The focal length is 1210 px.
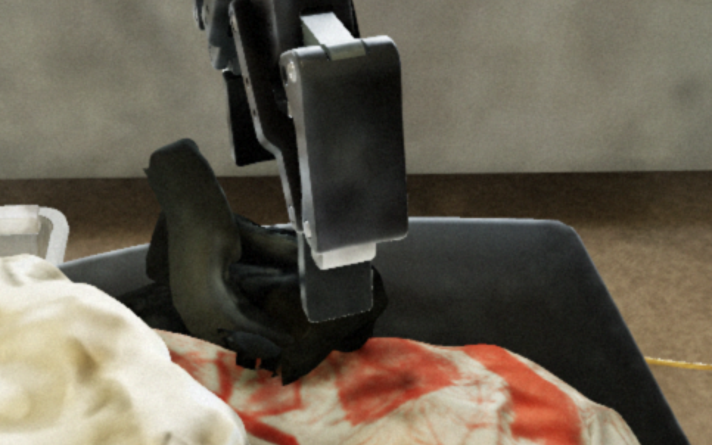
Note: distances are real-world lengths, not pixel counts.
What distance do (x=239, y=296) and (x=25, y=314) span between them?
0.07 meters

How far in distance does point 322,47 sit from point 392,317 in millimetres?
292

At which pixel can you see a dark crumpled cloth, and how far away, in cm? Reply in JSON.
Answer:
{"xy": [235, 304], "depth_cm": 40.6}

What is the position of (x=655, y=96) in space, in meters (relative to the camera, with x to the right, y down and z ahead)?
(0.316, -0.134, 1.258)

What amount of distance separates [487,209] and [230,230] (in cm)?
108.9

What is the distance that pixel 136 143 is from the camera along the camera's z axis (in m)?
1.29

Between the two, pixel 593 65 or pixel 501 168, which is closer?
pixel 593 65

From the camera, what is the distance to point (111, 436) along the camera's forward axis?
0.33 m

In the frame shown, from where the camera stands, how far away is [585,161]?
1325 mm

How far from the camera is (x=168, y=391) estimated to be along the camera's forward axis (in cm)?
34.5

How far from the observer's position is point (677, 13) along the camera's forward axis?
3.872 ft

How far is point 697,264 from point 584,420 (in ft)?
3.39

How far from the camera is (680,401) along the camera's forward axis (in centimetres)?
121.1

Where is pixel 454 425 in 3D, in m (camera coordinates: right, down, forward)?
(0.032, 0.066, 0.391)

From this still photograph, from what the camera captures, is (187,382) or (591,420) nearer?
(187,382)

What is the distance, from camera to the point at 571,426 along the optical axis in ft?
1.33

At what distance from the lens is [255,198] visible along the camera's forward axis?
1.51 m

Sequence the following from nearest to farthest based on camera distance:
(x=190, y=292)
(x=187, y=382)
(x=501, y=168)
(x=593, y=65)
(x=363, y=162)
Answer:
(x=363, y=162) < (x=187, y=382) < (x=190, y=292) < (x=593, y=65) < (x=501, y=168)
